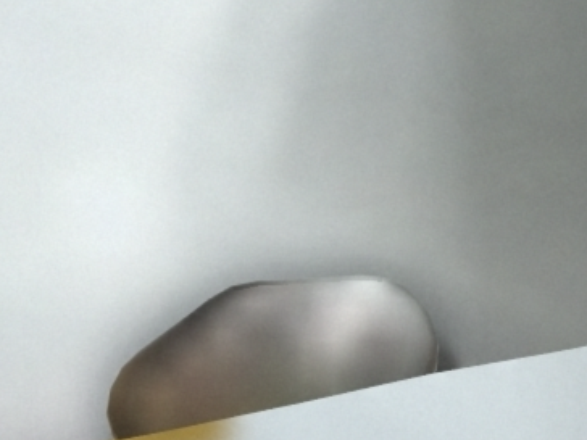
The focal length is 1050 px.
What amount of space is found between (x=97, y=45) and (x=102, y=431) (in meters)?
0.07

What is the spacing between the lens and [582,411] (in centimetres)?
10.9

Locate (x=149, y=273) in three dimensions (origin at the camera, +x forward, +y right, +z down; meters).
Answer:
(0.166, -0.023, 0.008)

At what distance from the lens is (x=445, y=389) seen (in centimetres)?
11.1

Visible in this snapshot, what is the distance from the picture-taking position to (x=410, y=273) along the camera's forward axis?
16.9 cm

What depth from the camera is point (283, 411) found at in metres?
0.11

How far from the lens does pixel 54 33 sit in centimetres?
18.4

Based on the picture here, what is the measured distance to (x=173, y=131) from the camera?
6.99 inches

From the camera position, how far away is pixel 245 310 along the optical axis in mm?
153

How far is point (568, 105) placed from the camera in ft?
0.60

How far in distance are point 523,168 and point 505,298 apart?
0.080 feet

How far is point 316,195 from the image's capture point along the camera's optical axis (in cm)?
17.4

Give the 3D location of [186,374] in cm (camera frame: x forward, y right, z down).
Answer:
(14.8, -1.5, 2.1)

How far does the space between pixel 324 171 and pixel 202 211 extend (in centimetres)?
2.2

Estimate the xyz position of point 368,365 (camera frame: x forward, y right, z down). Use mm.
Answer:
(150, 11, 21)
